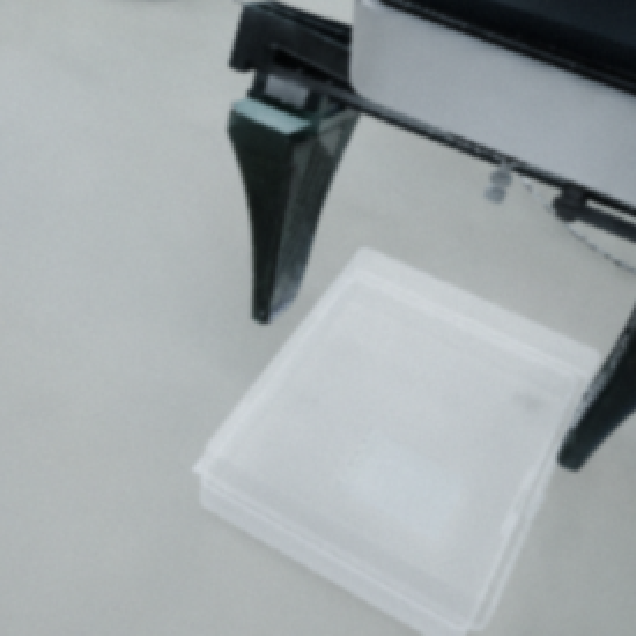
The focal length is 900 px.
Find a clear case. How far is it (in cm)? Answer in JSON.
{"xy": [440, 472], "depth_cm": 25.7}
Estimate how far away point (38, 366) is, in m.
0.307
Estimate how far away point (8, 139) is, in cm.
39.2
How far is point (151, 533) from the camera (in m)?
0.268
